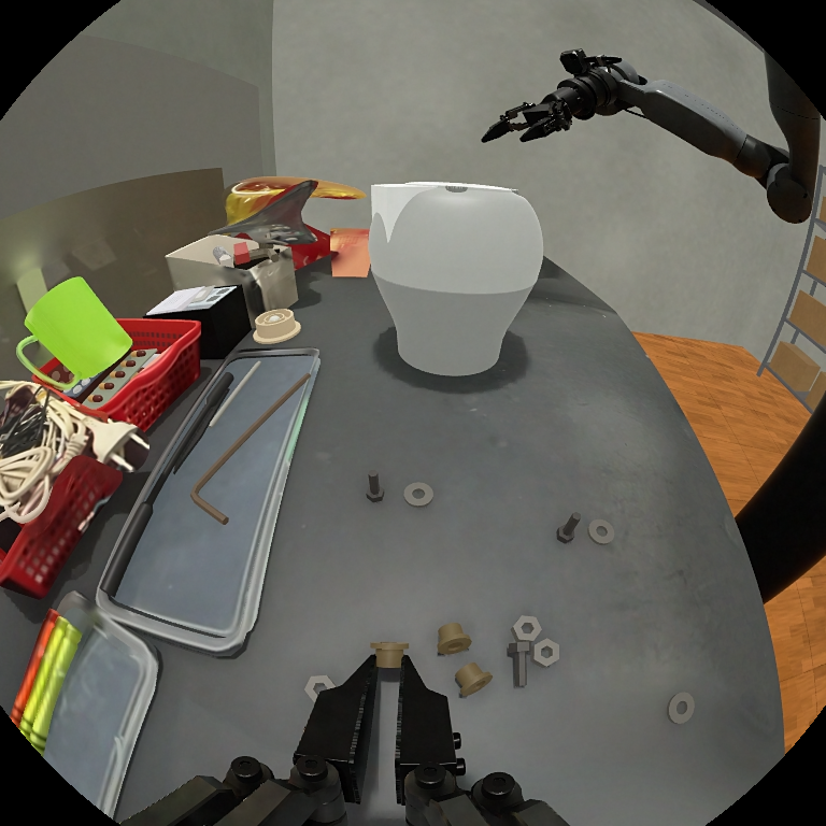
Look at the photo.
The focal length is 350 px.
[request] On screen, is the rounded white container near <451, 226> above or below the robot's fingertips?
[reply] above
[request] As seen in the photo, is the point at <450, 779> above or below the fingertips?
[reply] below
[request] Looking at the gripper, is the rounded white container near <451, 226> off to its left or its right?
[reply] right
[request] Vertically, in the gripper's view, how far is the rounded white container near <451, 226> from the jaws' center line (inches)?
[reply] up: 8.2 inches
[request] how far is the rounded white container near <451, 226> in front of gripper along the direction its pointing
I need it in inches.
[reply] about 2.4 inches
